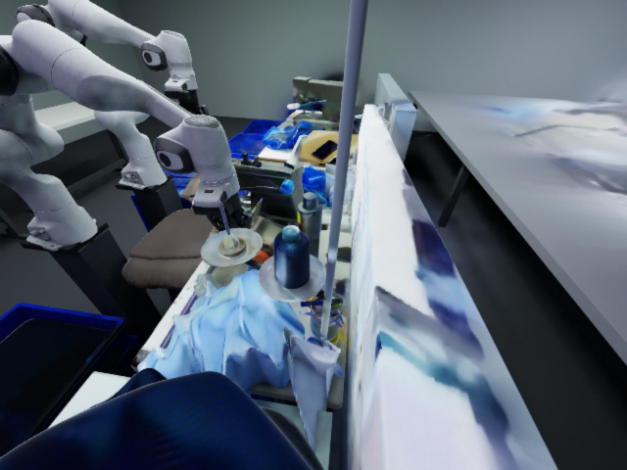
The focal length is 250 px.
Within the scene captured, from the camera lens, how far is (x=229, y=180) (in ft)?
1.994

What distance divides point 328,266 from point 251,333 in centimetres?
25.1

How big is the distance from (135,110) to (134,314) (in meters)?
1.010

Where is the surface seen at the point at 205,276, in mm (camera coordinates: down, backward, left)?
(131, -790, 341)

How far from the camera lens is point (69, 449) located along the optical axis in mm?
250

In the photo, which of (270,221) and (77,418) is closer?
(77,418)

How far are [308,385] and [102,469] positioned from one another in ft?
1.255

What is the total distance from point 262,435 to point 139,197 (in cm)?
138.5

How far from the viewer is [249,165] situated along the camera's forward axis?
2.731ft

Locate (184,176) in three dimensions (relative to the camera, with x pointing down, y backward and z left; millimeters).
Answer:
(-404, -1737, 892)

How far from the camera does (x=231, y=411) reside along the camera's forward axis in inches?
12.79

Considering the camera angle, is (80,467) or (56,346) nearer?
(80,467)

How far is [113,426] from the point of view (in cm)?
27.5

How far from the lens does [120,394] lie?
47.7 centimetres

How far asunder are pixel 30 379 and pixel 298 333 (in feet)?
3.720

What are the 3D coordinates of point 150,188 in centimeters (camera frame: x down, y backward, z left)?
(-23.2, -125.2, 81.4)

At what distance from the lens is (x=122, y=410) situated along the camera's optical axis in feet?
0.965

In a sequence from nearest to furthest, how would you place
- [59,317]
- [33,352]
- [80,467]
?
[80,467] < [33,352] < [59,317]

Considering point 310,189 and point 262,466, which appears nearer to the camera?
point 262,466

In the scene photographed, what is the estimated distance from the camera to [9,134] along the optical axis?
724 millimetres

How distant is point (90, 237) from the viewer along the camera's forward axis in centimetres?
95.5

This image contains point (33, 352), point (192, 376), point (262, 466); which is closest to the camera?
point (262, 466)

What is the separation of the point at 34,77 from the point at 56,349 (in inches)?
40.87
